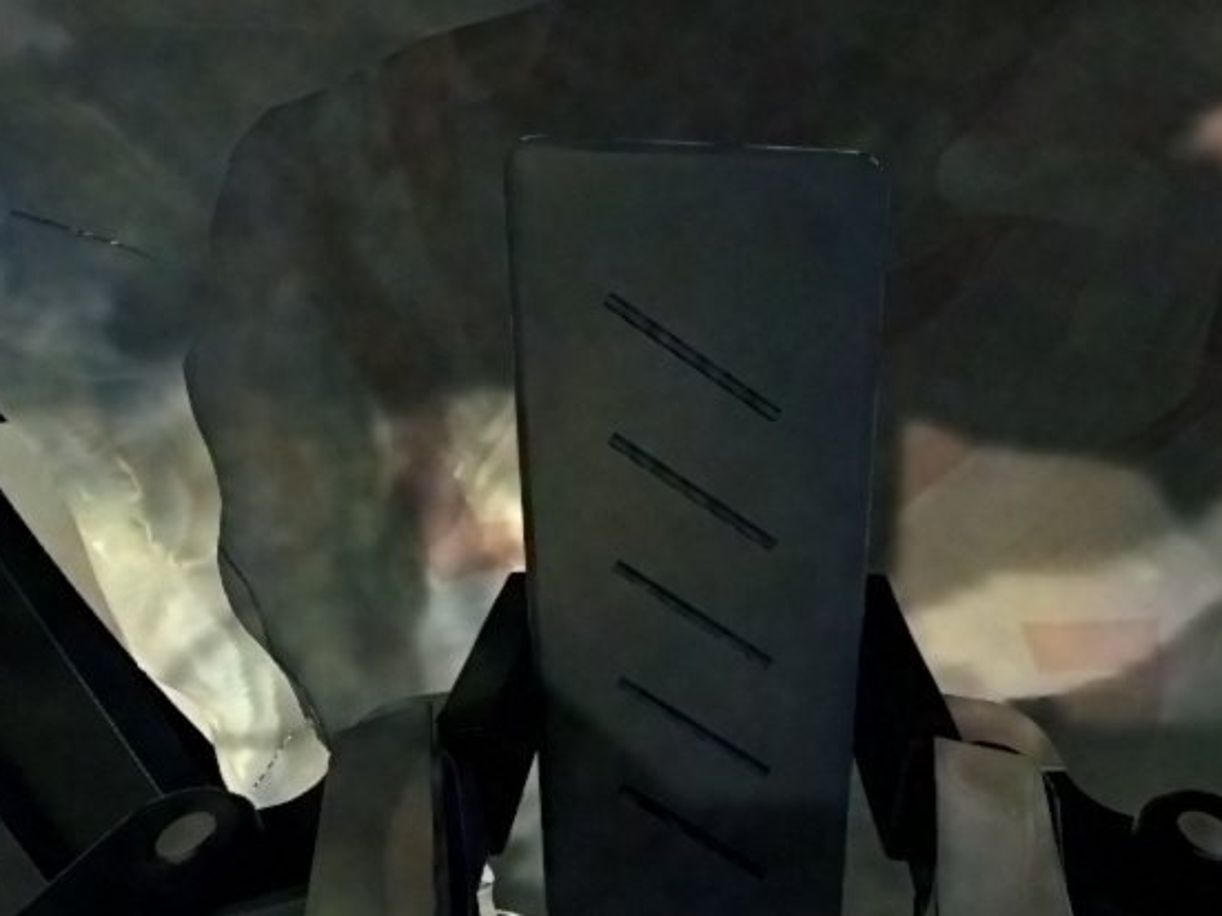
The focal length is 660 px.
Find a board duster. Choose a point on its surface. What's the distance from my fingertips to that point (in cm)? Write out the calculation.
Where the fingertips would meet: at (696, 612), depth ≈ 11.8 cm
Board duster: at (713, 790), depth ≈ 9.9 cm
Forward = object depth − fingertip depth = 9.9 − 11.8 = -1.9 cm
Right of the fingertips ≈ 0.2 cm
Down from the fingertips ≈ 2.3 cm
Straight-line distance = √(forward² + right² + down²) = √((-1.9)² + 0.2² + 2.3²) = 3.0 cm
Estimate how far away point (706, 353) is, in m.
0.084
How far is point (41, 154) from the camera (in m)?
0.091
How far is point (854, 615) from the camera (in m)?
0.092
